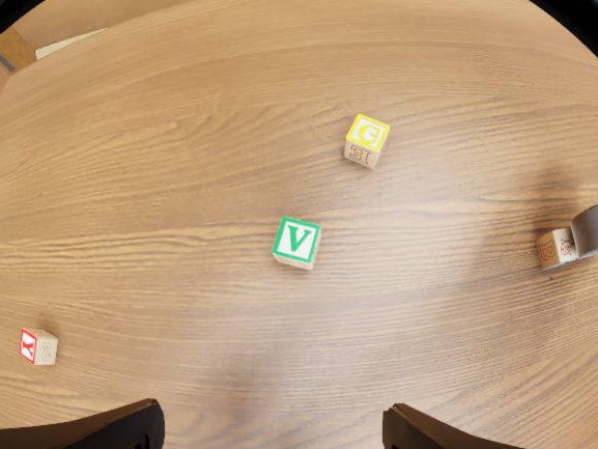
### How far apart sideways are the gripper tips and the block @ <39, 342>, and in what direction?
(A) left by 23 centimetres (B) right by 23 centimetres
A

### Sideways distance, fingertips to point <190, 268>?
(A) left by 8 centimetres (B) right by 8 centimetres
A

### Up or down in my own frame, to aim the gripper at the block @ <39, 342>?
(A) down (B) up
A

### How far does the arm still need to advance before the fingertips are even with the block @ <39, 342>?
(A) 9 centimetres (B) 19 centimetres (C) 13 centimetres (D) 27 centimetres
C

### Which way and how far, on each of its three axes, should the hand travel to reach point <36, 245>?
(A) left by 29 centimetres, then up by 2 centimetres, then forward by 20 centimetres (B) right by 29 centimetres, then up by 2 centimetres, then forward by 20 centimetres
A

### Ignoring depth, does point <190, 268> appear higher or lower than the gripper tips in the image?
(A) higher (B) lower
A

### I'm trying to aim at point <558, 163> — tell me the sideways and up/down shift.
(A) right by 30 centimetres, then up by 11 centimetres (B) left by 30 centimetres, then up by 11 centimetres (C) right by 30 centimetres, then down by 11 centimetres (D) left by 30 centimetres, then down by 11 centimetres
A

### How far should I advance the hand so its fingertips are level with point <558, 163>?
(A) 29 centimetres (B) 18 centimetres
B

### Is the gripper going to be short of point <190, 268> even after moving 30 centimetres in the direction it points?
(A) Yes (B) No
B

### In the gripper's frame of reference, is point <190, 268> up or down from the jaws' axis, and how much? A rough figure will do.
up by 1 centimetre

